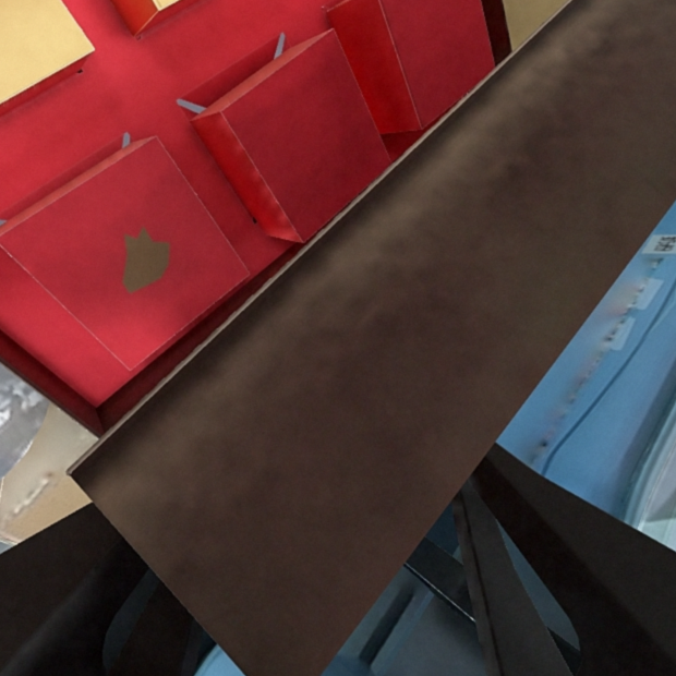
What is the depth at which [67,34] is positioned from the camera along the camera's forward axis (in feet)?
0.576

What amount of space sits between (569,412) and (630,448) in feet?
0.194

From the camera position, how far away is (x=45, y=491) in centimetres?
38.6

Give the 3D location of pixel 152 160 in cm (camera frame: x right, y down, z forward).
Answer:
(-8.5, -8.1, 20.5)

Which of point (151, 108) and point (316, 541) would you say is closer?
point (316, 541)

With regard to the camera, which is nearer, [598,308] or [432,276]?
[432,276]

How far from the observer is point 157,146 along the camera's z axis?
205 mm

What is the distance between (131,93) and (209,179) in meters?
0.057

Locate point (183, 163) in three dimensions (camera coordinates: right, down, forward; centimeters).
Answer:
(-8.9, -10.1, 25.9)

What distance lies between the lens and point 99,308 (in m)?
0.209

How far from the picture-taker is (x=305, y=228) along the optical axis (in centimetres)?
26.0

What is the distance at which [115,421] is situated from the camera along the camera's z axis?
0.254 metres

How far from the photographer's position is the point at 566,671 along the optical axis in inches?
3.27

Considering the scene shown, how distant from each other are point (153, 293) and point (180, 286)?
0.014m

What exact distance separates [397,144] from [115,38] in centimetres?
19.6

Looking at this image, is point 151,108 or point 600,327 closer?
point 151,108

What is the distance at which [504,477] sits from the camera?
7.9 centimetres
